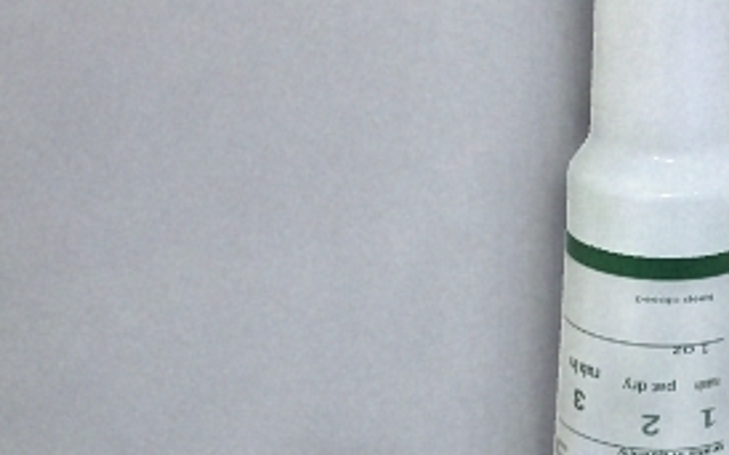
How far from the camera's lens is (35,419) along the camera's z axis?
9.13 inches

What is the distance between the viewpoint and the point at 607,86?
0.639 ft

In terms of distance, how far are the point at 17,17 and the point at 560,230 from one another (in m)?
0.07

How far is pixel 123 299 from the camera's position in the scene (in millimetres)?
227

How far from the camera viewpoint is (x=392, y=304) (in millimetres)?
224

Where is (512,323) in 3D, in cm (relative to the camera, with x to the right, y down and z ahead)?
(1.9, 1.2, 22.3)

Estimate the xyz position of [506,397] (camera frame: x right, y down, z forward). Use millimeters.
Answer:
(18, 22, 225)

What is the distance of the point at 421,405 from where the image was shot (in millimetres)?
227

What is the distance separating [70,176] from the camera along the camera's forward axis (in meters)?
0.22

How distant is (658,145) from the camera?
0.633 ft

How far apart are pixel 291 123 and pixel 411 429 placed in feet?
0.14

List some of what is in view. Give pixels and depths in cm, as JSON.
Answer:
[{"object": "white tube", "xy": [639, 379], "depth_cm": 20.0}]

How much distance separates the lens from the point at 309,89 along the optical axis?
217 mm

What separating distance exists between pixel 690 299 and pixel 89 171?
77 millimetres
